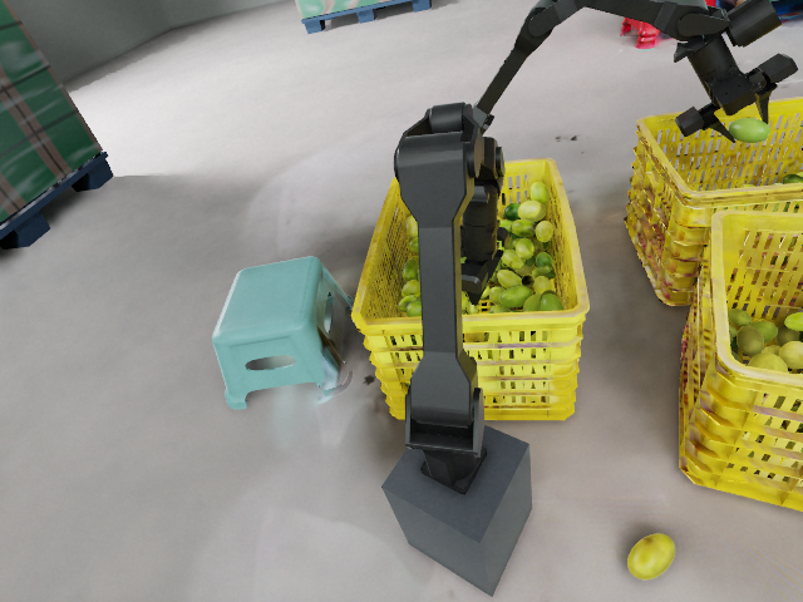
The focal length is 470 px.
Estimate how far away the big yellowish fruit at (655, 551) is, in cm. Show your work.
Physical size ≈ 7.1 cm
Endpoints: (632, 575), (669, 538)
Size in the image = √((669 − 632)² + (575 − 538)²) = 52 px
Distance from the camera = focal length × physical size / size in the image = 470 × 7.1 / 52 = 64.2 cm
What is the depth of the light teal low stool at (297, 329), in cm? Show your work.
Physical size ≈ 28.1 cm
Endpoints: (212, 342), (343, 322)
Size in the image = √((343 − 212)² + (342 − 322)²) = 133 px
Distance from the camera = focal length × physical size / size in the image = 470 × 28.1 / 133 = 99.3 cm
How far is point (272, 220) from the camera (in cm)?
160.2
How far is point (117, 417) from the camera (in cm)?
104.9
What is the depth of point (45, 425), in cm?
107.5
